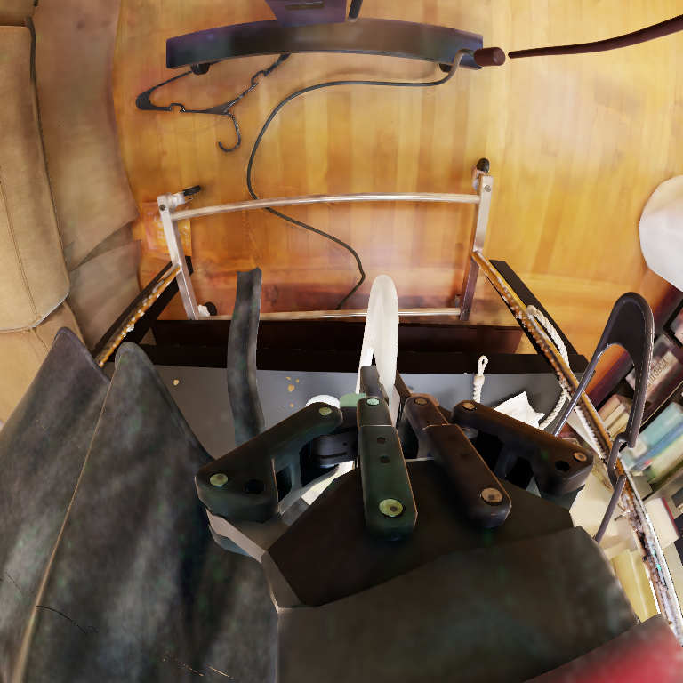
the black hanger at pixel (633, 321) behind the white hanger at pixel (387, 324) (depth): 30 mm
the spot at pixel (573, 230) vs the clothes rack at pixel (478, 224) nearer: the clothes rack at pixel (478, 224)
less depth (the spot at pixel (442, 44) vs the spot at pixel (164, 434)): the spot at pixel (164, 434)
